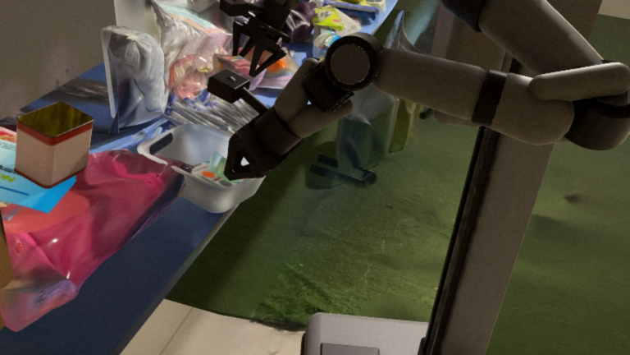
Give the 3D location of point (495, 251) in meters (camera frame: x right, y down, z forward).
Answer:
(0.355, 0.146, 1.245)

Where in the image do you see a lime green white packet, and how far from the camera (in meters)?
[338,21], 1.831 meters

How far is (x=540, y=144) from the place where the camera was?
0.706 metres

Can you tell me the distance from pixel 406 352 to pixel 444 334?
0.830 ft

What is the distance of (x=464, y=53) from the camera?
1.002m

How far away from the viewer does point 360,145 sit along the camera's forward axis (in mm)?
2577

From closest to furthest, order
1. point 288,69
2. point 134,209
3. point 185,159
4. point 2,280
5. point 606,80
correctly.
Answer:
point 606,80 < point 2,280 < point 134,209 < point 185,159 < point 288,69

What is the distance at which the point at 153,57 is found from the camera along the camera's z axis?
1.250 m

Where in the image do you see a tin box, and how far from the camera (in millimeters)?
(52,154), 963 millimeters

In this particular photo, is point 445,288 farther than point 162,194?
Yes

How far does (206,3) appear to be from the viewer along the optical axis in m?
1.625

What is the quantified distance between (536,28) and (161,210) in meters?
0.635

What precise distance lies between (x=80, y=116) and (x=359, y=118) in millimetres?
1552

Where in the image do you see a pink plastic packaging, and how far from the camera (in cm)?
[38, 248], 88.6 cm

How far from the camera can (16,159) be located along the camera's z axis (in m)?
0.990

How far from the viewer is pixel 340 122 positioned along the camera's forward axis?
2679 millimetres

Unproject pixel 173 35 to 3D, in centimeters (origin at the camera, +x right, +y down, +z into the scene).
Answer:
(-30.4, -30.4, 135.7)

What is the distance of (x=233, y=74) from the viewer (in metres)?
0.835

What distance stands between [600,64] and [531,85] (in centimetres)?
9.5

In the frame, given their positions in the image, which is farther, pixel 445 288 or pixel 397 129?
pixel 397 129
